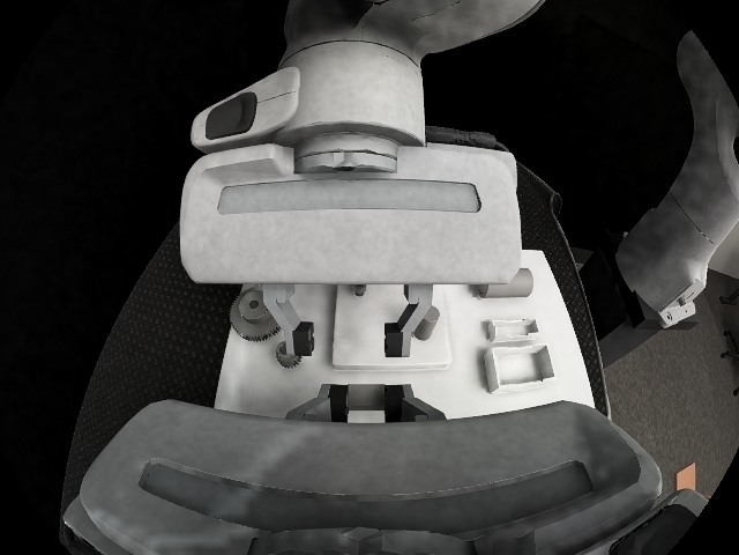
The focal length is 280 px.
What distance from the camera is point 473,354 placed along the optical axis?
0.251 meters

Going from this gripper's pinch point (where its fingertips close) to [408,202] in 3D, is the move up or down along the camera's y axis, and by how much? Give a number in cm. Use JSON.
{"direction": "up", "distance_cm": 10.4}

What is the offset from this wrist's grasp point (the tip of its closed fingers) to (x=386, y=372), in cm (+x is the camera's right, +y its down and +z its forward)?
(1.7, 1.9, 9.2)

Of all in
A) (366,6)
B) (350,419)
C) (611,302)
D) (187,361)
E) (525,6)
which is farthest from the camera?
(611,302)

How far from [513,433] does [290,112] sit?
0.526 ft

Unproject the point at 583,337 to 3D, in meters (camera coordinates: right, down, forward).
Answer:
(0.259, 0.072, 0.265)

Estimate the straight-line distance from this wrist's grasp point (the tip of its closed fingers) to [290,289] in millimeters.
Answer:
75

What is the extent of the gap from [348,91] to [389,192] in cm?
5.5

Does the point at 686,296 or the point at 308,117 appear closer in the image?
the point at 308,117

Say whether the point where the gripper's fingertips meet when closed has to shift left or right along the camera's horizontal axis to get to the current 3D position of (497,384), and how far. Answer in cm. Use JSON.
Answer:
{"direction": "right", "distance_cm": 11.3}

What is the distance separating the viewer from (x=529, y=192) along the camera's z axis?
0.432 m

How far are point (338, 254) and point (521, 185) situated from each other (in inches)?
17.75

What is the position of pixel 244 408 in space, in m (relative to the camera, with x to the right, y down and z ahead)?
(-0.112, 0.118, 0.215)

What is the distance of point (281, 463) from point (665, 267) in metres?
0.458

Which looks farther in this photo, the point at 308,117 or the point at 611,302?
the point at 611,302

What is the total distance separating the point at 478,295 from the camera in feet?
0.959

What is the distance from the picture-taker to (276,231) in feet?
0.455

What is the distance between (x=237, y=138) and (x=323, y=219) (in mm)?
62

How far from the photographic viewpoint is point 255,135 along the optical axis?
0.116 meters

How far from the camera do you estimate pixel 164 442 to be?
0.228 ft

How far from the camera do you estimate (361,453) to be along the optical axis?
79mm

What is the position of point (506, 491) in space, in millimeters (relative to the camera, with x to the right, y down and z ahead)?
(40, 63, 59)

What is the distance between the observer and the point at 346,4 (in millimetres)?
95

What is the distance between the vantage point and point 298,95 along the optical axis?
0.351 feet

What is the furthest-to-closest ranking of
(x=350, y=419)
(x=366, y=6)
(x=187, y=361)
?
(x=187, y=361) → (x=350, y=419) → (x=366, y=6)

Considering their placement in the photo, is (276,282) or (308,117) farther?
(276,282)

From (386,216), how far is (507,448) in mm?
115
